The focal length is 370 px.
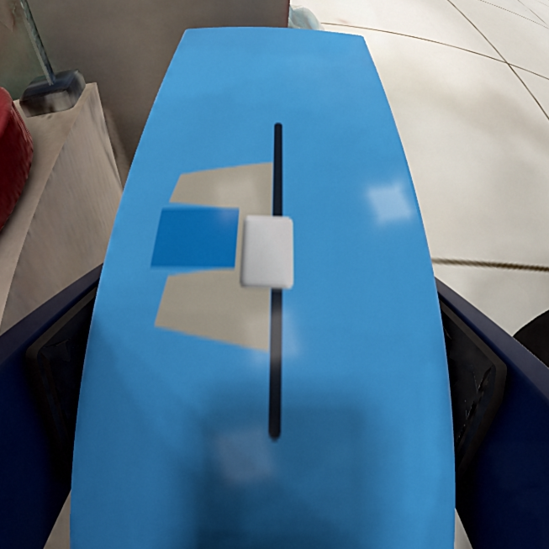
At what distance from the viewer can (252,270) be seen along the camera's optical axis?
0.057 meters

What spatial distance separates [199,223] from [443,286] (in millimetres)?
48

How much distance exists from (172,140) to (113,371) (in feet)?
0.155

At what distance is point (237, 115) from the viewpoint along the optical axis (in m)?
0.075

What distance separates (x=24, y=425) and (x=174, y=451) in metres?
0.021

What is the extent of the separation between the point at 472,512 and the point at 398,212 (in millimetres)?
52

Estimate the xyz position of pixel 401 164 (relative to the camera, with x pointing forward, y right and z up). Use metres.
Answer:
(0.071, 0.026, 0.023)

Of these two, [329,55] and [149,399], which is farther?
[329,55]

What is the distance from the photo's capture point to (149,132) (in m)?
0.073

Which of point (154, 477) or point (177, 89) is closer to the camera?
point (154, 477)

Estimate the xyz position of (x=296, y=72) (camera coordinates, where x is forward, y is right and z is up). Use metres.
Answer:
(0.085, 0.006, 0.052)

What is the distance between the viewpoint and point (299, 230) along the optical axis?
6.1 cm

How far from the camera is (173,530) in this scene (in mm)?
39

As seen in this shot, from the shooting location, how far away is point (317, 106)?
78 mm

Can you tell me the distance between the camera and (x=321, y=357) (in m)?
0.051

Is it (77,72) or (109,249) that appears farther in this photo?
(77,72)

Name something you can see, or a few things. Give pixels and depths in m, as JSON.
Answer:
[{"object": "light blue box", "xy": [212, 431], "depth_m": 0.046}]

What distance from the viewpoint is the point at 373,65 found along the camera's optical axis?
0.090 metres
